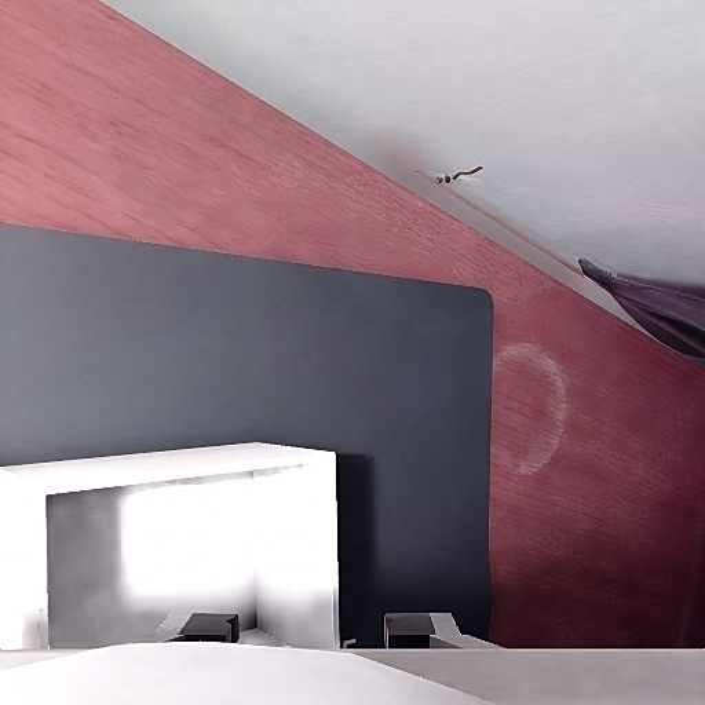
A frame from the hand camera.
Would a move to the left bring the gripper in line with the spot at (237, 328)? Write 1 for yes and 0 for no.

1

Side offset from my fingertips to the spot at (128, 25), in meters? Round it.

Left: 0.08 m.

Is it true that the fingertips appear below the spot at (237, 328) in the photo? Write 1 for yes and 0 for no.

1.

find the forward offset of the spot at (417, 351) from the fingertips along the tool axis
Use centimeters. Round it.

About 22 cm.

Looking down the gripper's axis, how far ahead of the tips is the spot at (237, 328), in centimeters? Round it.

About 16 cm.

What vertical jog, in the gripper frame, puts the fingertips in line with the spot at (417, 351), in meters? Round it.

Up: 0.07 m.

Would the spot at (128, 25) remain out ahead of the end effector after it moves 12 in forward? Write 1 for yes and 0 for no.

0

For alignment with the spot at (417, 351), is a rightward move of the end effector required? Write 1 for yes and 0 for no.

1

